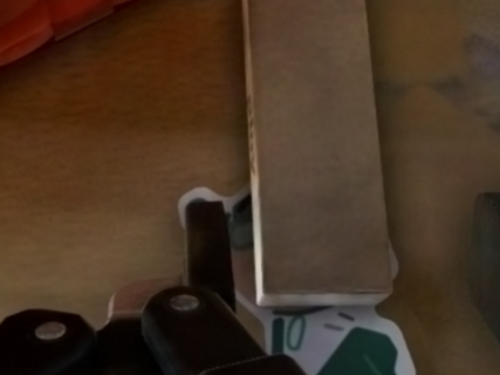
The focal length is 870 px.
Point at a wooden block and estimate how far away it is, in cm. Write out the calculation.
Location: (292, 43)
Edges: (248, 135), (377, 129)
Size in pixels = sqrt((377 - 248)**2 + (135 - 129)**2) = 129 px
Actual size ~ 2.6 cm
Depth = focal length * actual size / size in pixels = 870 * 2.6 / 129 = 17.5 cm
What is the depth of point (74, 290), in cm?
18.5
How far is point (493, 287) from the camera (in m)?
0.152
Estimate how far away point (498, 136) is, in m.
0.192
